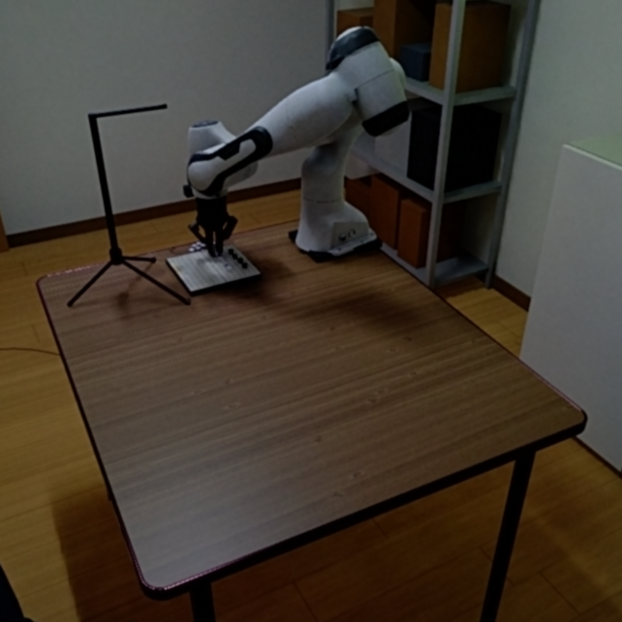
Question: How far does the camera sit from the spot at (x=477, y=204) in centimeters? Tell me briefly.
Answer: Approximately 320 cm.

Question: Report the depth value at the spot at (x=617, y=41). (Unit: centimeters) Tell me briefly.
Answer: About 234 cm.

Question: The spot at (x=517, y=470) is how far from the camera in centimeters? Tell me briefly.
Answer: Somewhere near 147 cm.

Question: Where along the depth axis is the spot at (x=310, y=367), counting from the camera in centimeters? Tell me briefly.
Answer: I'd estimate 147 cm.

